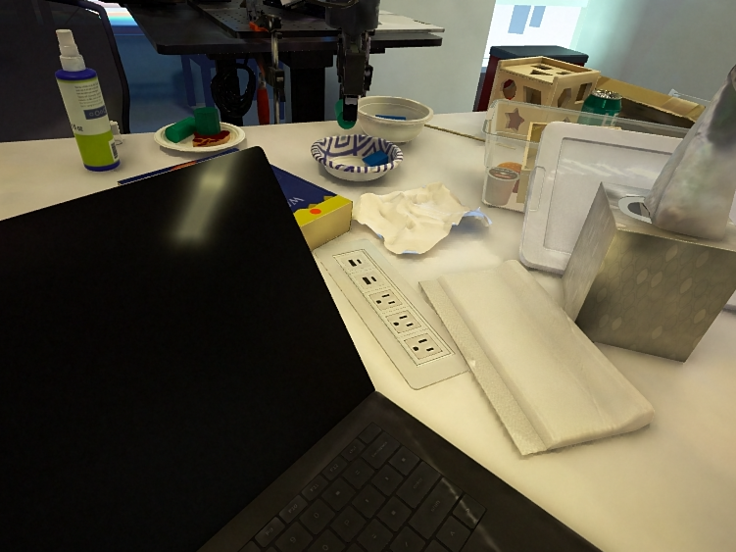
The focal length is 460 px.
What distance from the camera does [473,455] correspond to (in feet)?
1.178

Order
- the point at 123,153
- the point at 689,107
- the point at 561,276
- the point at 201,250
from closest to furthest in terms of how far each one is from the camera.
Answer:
the point at 201,250 < the point at 561,276 < the point at 123,153 < the point at 689,107

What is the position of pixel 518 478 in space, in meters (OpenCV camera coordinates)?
(0.114, 0.153, 0.346)

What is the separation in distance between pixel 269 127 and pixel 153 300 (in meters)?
0.707

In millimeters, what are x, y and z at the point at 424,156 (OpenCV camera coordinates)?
(105, -221, 854)

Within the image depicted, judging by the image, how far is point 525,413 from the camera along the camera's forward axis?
38.8cm

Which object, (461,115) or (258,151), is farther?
(461,115)

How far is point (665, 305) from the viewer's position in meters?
0.432

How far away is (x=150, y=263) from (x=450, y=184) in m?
0.567

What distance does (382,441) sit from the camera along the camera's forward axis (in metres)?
0.347

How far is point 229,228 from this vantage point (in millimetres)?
322

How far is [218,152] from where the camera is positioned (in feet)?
2.617

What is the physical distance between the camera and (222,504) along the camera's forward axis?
11.46 inches

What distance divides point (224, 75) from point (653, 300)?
2.823ft

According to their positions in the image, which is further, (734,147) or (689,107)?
(689,107)

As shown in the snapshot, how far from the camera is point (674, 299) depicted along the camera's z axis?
42.6 cm

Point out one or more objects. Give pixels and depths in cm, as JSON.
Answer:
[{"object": "white rectangular slab", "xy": [495, 329], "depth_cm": 46.0}, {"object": "blue spray bottle", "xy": [89, 121], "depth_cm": 65.7}, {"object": "silver tissue box", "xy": [688, 276], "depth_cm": 41.1}, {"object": "blue patterned paper bowl", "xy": [345, 147], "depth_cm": 80.6}]

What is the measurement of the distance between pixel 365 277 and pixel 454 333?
0.127m
